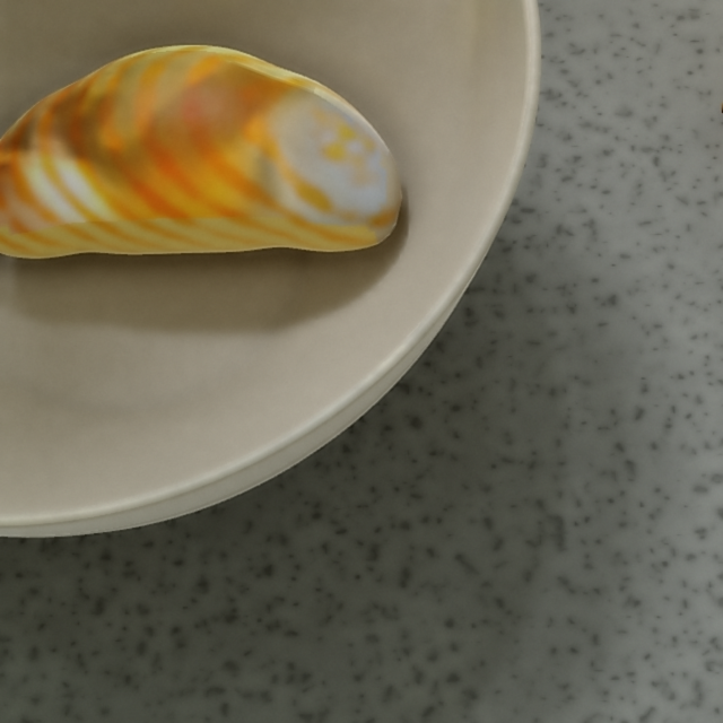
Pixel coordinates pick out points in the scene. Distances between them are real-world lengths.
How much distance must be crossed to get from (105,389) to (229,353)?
0.031 meters

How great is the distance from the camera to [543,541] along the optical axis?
37.0 centimetres

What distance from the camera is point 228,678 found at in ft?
1.187

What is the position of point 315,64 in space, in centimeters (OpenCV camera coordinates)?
(-1.1, -7.4, 39.7)

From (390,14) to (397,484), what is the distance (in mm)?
112

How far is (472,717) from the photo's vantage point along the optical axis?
356mm

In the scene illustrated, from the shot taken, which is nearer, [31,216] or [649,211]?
[31,216]

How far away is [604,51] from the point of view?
41.5 centimetres

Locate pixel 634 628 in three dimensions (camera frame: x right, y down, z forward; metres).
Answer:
(0.062, 0.061, 0.362)

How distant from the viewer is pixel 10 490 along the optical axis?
1.139 feet

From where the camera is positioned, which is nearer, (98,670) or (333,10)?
(98,670)

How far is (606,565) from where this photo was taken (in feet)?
1.205

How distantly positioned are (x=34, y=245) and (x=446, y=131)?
101 millimetres

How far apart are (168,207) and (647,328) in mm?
120

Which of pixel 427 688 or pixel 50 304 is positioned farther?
pixel 50 304

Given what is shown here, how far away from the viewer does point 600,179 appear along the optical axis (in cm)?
40.2

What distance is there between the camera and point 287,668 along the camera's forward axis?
14.26 inches

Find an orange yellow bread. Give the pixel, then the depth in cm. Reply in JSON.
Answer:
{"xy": [119, 138], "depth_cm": 36.0}
